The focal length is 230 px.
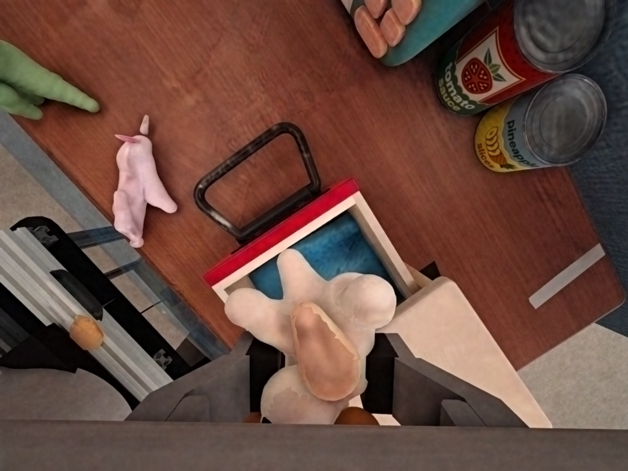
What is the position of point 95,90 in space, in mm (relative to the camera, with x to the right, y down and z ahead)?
(-187, -125, 198)

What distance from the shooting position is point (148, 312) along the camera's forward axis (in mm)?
922

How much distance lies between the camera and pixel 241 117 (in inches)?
8.21

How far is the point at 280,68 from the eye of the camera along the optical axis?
0.667 ft

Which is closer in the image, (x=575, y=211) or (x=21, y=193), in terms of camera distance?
(x=575, y=211)

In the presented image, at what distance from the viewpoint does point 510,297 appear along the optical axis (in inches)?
10.03

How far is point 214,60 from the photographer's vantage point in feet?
0.654

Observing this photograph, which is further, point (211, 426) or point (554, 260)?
point (554, 260)

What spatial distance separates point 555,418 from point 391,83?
5.790ft

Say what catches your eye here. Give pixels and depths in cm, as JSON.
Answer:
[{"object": "pineapple can", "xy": [532, 137], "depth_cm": 17.5}, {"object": "pink plush toy", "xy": [129, 197], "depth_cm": 19.7}, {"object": "open drawer", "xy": [224, 280], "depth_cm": 14.7}, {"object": "green plush toy", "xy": [30, 78], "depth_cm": 16.7}]

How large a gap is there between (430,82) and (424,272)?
0.182 meters

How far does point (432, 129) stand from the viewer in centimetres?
21.9

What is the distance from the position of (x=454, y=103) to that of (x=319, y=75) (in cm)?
12.2

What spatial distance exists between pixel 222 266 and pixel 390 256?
0.107 meters

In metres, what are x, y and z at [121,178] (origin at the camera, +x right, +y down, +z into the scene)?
(-0.162, -0.048, 0.195)

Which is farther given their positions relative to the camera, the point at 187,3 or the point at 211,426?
the point at 187,3

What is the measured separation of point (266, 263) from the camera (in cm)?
19.2

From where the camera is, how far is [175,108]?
0.670ft
